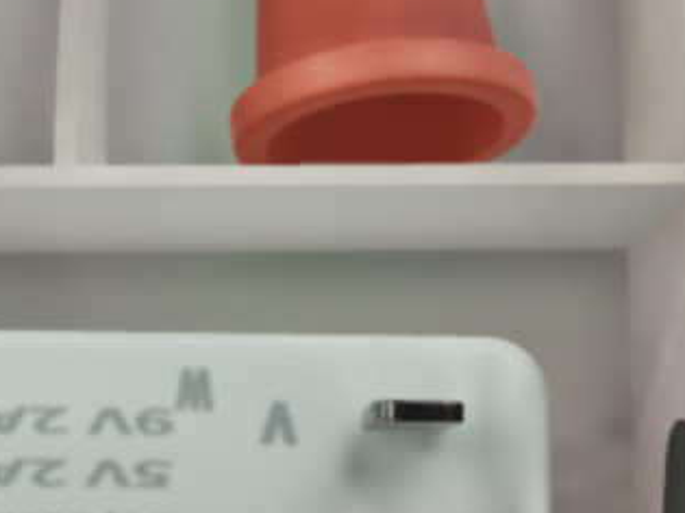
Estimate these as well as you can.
how far apart the small white block at 385,466 and the spot at pixel 405,377
Tell me briefly. -> ~7 millimeters
Need to know how much deeper the spot at pixel 233,296 is than the spot at pixel 194,494. Tell me briefly. -> Approximately 52 millimeters.
Please report the distance between the lens and the small white block at 385,466. Tell me briefly. -> It's about 135 millimeters away.
What depth would a depth sensor at the camera report for the spot at pixel 109,355? Tell me briefly. -> 136 millimeters from the camera.
From this vantage point, how far off is the spot at pixel 229,214? Tell me briefly. -> Roughly 168 millimeters from the viewpoint.
Which is more close to camera, the spot at pixel 405,377 or the spot at pixel 31,94? Tell me briefly. -> The closer one is the spot at pixel 405,377.
